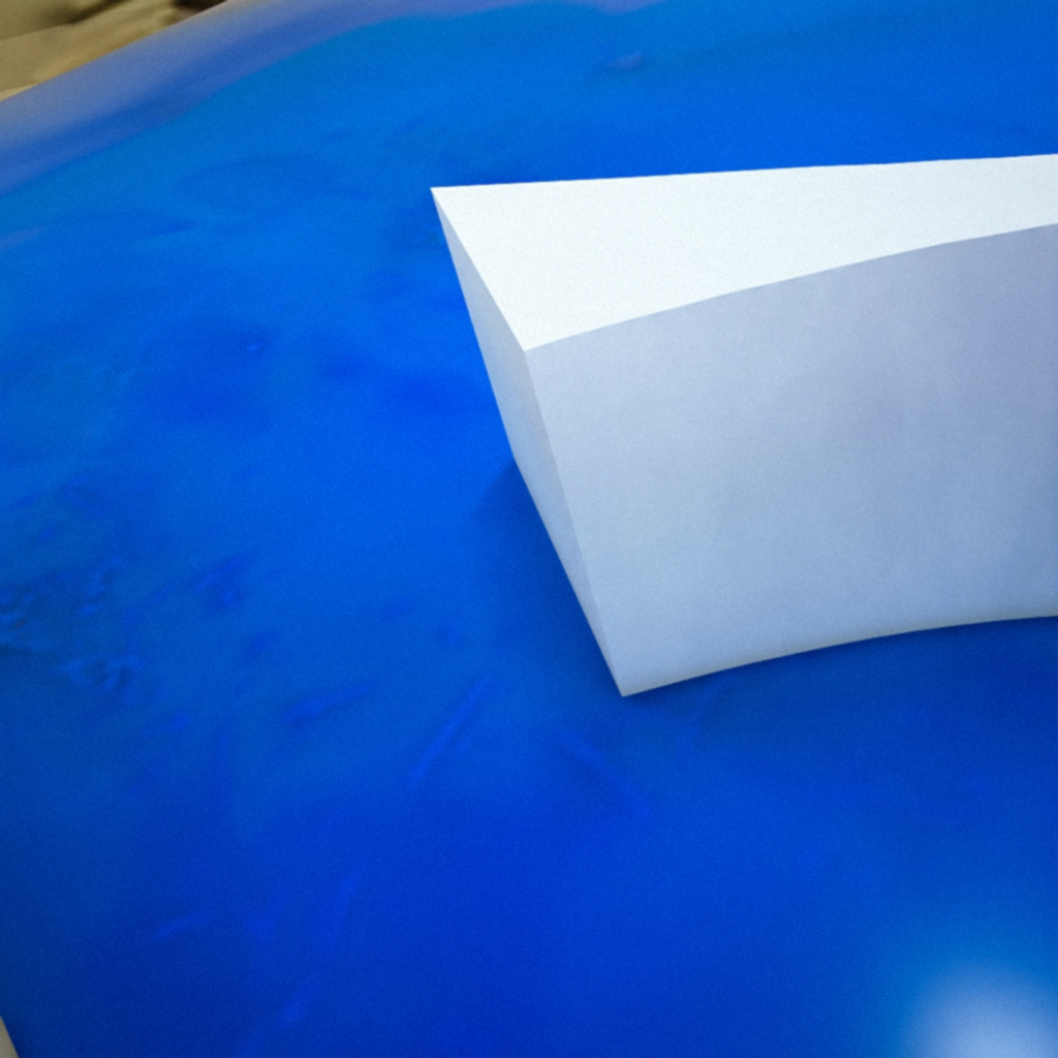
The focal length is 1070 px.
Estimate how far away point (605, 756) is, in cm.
28.3
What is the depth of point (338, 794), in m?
0.30
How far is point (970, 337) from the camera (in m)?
0.24
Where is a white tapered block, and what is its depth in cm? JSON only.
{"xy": [864, 436], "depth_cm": 25.7}
